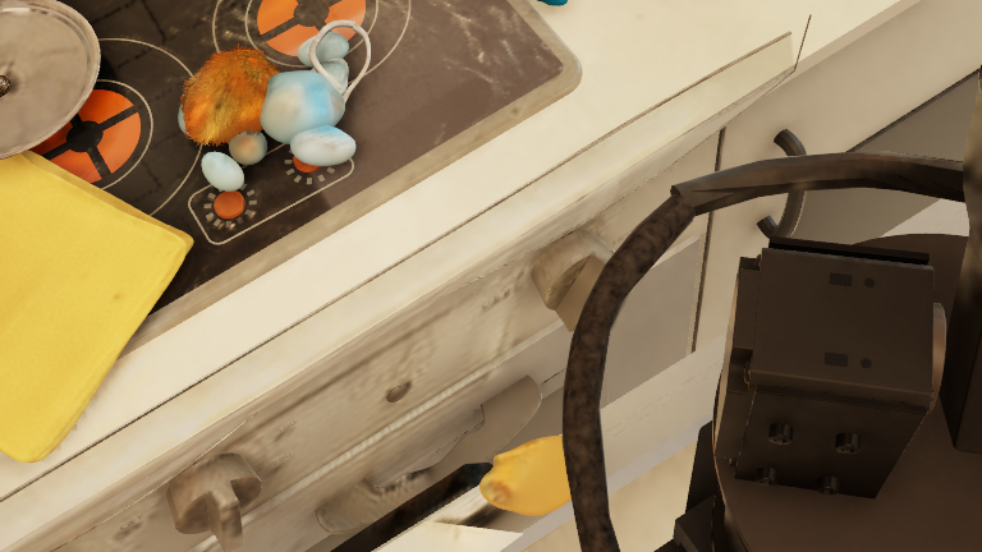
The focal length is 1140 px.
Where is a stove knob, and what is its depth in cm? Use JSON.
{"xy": [212, 507], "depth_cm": 46.7}
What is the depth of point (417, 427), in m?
0.563
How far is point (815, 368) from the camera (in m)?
0.199
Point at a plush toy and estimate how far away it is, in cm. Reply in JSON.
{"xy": [307, 101], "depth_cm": 46.2}
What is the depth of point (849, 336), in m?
0.201
